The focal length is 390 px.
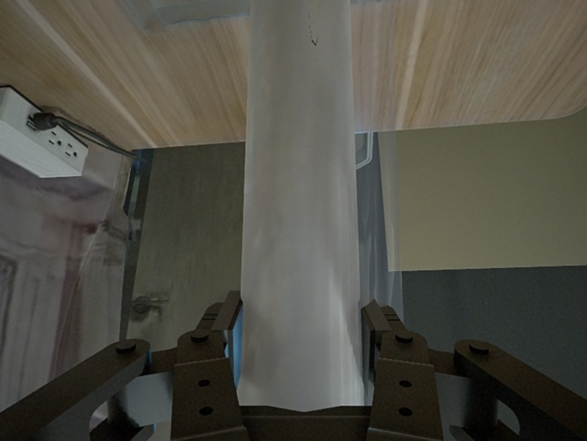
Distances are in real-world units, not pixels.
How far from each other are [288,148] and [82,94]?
0.423 metres

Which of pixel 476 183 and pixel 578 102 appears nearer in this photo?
pixel 578 102

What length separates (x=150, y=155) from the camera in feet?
6.396

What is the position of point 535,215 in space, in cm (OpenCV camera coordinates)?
(95.1, -2.0, 155.1)

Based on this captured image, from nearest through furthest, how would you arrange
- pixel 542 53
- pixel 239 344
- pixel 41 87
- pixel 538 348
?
1. pixel 239 344
2. pixel 542 53
3. pixel 41 87
4. pixel 538 348

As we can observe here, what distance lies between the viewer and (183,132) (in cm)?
53.5

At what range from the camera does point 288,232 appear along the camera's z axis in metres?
0.131

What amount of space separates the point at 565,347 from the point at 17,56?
1724mm

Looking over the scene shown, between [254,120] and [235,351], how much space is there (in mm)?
83

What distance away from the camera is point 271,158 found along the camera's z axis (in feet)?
0.458

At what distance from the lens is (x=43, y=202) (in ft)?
1.913

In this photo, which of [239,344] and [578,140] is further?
[578,140]

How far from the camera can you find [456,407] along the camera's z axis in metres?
0.102

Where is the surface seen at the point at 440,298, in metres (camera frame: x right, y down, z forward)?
(0.577, 0.304, 1.545)

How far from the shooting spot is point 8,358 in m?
0.502

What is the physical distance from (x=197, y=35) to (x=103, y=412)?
473 mm

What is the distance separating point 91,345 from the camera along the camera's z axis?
0.546 meters
